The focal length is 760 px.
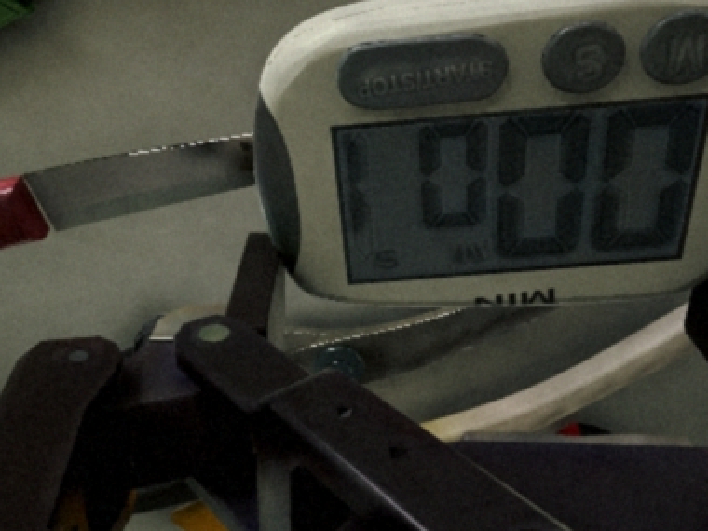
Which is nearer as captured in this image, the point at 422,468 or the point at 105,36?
the point at 422,468

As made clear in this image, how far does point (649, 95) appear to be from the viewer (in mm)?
124

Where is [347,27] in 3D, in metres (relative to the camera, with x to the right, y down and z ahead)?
(-0.001, -0.037, 0.118)

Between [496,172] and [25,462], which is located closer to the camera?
[25,462]

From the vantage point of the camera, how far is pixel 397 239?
0.14m

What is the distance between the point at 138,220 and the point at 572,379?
0.15 meters

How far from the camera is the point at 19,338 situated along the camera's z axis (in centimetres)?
26.3

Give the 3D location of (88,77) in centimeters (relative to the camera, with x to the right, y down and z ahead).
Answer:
(-7.4, -5.2, 20.8)

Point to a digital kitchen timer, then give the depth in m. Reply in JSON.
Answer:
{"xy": [520, 149], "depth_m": 0.130}

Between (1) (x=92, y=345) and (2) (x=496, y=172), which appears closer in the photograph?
(1) (x=92, y=345)

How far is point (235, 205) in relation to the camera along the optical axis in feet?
0.77

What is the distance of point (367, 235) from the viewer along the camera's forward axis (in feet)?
0.46

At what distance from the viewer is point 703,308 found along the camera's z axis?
6.09 inches

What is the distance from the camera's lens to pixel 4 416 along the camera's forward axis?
93 mm

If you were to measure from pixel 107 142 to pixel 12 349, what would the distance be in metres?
0.09

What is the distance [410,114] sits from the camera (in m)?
0.13

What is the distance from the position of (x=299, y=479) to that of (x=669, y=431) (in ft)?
0.80

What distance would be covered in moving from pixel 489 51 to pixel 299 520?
74mm
